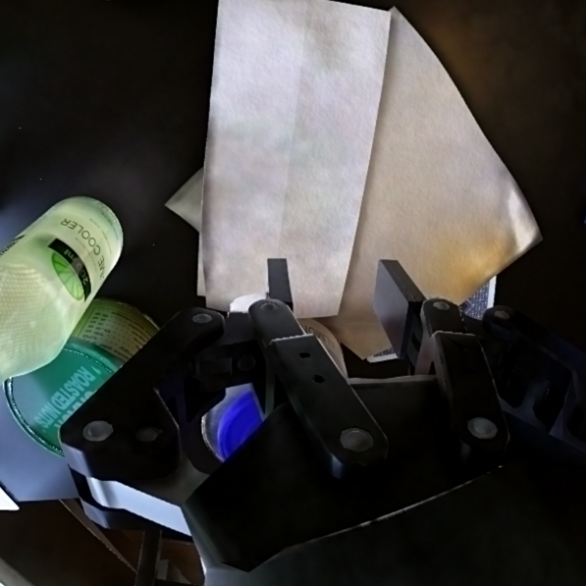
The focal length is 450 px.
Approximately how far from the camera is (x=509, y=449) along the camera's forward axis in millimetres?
82

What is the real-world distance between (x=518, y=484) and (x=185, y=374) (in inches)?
4.07

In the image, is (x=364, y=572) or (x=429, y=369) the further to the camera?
(x=429, y=369)

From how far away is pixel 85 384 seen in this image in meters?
0.21

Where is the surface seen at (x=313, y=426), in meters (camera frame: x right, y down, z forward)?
(0.004, 0.024, 0.080)

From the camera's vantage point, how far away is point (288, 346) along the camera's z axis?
0.10 meters

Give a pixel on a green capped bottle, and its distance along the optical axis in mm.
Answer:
(33, 289), 146 mm

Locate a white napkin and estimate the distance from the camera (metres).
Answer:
(319, 145), 0.218 metres

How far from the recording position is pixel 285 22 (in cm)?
18.7

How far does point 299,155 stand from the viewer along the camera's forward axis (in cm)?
21.8

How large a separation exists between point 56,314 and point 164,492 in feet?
0.34

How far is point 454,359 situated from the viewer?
99 mm

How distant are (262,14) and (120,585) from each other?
6.258 ft

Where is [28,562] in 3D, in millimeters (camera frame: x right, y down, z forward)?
(-772, 848, 1050)

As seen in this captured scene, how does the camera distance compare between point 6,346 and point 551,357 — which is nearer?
point 551,357

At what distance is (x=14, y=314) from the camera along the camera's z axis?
0.451 ft

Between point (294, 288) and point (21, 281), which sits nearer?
point (21, 281)

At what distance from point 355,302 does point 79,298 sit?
0.16m

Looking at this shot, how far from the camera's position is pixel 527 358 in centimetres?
12.3
